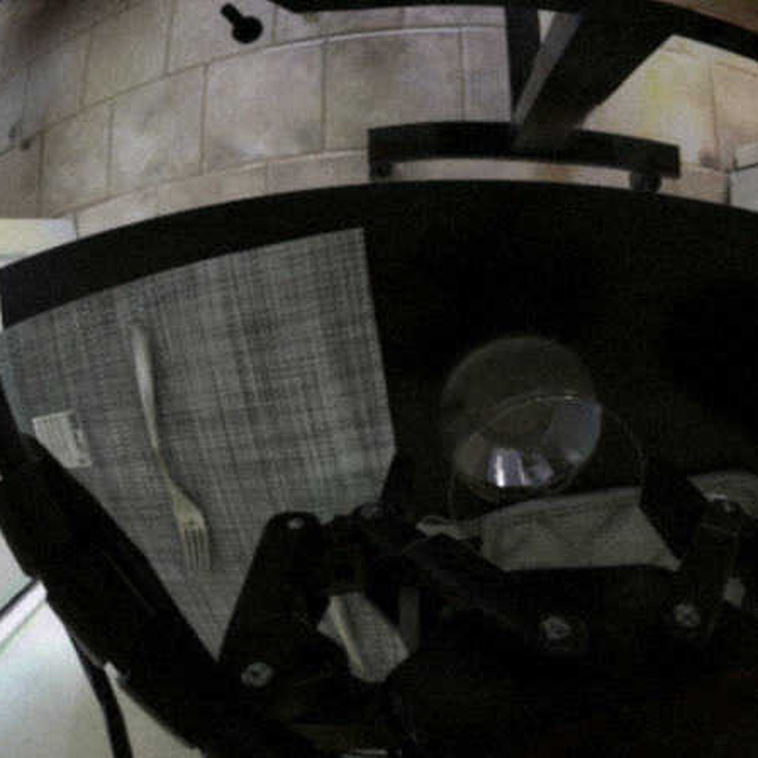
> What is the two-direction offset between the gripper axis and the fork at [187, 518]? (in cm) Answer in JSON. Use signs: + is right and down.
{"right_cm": -20.9, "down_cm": 8.5}
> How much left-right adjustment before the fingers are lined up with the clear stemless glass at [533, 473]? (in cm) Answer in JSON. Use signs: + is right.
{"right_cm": 1.7}
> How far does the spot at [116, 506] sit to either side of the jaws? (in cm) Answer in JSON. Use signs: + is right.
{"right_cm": -28.1}
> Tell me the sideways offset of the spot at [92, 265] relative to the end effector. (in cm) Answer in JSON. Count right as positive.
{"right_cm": -26.2}
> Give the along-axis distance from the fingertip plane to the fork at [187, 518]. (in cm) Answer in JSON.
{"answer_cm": 7.9}
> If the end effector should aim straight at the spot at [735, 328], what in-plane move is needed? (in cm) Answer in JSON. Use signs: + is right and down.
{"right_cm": 14.4, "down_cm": -4.9}
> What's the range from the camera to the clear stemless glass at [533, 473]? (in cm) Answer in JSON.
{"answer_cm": 23.9}
